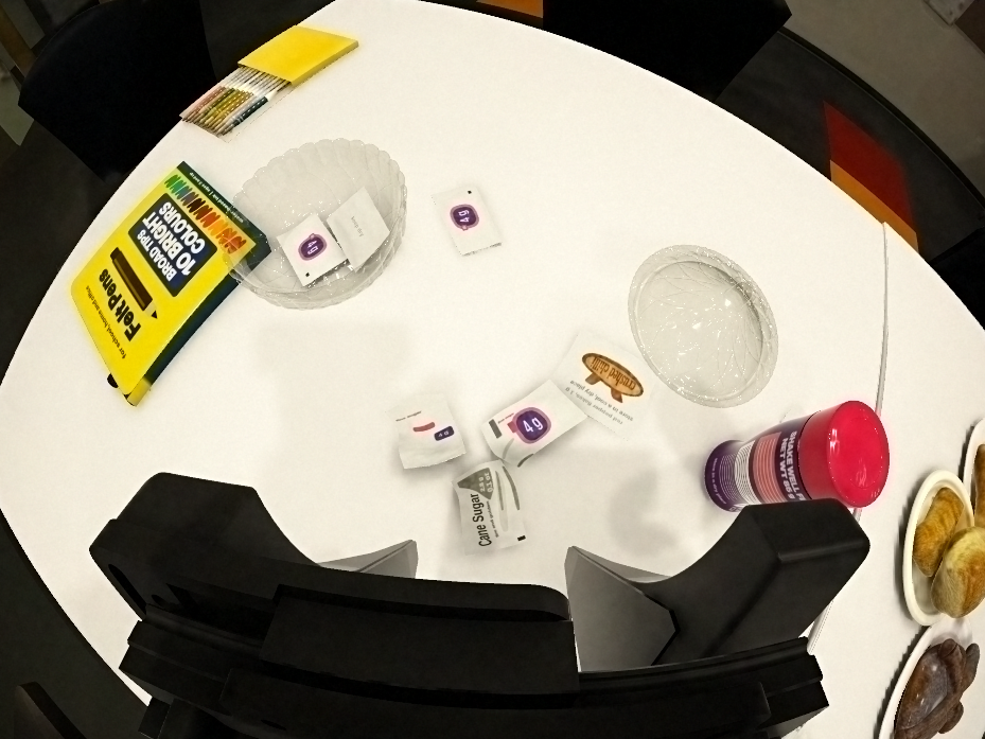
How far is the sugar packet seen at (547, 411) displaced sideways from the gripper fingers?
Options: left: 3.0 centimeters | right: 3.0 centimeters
right: 3.0 centimeters
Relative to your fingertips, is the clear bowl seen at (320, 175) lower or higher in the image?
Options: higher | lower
higher
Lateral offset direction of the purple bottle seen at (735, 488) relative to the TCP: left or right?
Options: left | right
right
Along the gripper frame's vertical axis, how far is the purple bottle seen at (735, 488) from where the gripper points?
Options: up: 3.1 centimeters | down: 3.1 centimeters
down: 3.1 centimeters
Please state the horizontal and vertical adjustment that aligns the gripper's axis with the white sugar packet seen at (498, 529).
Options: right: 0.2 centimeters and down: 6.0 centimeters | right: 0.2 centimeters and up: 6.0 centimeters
right: 0.2 centimeters and down: 6.0 centimeters
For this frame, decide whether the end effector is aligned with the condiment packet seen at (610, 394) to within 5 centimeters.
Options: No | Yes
No
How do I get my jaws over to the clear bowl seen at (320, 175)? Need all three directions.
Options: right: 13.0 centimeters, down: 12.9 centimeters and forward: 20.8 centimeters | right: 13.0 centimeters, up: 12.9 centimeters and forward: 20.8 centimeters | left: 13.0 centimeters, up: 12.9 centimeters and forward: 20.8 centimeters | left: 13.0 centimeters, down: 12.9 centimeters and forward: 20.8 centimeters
left: 13.0 centimeters, up: 12.9 centimeters and forward: 20.8 centimeters
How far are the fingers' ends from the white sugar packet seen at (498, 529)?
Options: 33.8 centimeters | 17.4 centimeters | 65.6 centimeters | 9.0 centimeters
9.0 centimeters
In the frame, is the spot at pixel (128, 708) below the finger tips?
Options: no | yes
yes
